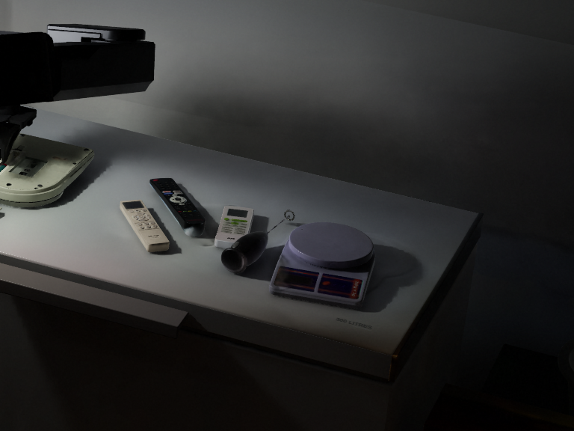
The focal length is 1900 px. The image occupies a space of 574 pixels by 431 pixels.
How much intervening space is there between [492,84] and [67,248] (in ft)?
2.910

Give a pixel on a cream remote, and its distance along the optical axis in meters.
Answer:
(139, 215), 3.331 meters

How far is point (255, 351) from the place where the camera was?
3116 mm

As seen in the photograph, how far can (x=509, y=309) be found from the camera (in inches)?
147.90

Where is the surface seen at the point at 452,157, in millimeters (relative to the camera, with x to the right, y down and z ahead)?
(320, -112, 3665)

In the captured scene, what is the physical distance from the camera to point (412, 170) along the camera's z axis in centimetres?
370.5

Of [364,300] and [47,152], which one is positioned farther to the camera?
[47,152]

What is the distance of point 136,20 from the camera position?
3767 millimetres

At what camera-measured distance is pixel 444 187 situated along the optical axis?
12.128 ft

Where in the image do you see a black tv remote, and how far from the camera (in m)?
[164, 188], 3.434 m

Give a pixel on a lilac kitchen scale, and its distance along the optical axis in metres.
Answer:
(321, 269), 3.207 metres

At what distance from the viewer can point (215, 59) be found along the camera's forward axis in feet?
12.289

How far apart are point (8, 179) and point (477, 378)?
3.529 feet

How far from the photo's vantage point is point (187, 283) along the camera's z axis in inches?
124.66

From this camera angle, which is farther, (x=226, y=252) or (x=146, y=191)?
(x=146, y=191)

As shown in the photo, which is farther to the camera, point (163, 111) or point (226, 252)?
point (163, 111)

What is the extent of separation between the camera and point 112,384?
10.630 feet

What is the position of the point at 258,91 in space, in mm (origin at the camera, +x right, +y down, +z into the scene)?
(-57, -244, 3745)

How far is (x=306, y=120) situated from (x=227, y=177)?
27.0 centimetres

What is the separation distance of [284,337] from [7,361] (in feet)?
1.739
